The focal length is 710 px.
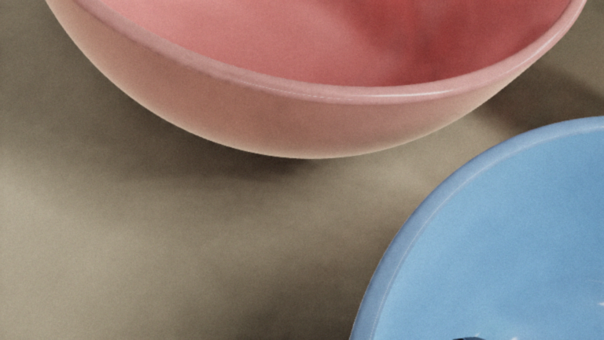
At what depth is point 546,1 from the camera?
16.6 cm

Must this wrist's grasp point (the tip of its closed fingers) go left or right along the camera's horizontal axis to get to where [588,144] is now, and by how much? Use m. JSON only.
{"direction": "right", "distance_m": 0.044}

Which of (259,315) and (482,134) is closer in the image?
(259,315)

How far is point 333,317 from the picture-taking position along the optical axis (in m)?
0.16

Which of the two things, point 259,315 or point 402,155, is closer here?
point 259,315

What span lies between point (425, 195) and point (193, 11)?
81 millimetres

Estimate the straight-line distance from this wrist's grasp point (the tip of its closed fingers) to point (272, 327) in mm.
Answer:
58

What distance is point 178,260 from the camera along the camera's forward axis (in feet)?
0.53

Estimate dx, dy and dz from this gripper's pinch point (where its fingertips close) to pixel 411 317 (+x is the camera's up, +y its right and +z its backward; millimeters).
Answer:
(-2, 12, -34)

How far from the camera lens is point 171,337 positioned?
15.3 centimetres

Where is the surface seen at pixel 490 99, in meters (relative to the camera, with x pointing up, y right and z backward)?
(0.021, 0.055, -0.208)

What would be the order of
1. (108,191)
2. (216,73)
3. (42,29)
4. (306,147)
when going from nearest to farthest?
1. (216,73)
2. (306,147)
3. (108,191)
4. (42,29)

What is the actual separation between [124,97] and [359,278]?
75mm

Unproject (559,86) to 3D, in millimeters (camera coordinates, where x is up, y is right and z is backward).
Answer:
(25, 78, -216)

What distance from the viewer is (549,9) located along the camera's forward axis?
0.16 metres

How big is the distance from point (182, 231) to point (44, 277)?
0.104 ft

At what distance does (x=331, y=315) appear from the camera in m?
0.16

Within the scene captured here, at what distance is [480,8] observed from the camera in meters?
0.19

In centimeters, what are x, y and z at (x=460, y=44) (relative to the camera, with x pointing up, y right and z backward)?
(3.4, 4.3, -19.2)

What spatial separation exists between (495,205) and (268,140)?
0.149 ft

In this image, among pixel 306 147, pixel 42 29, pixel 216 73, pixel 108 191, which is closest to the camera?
pixel 216 73

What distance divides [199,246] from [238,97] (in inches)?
2.07

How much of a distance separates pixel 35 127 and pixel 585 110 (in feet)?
0.51

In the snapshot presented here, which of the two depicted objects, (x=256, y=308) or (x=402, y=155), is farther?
(x=402, y=155)

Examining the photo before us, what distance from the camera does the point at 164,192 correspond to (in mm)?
171

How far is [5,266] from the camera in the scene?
0.15 metres
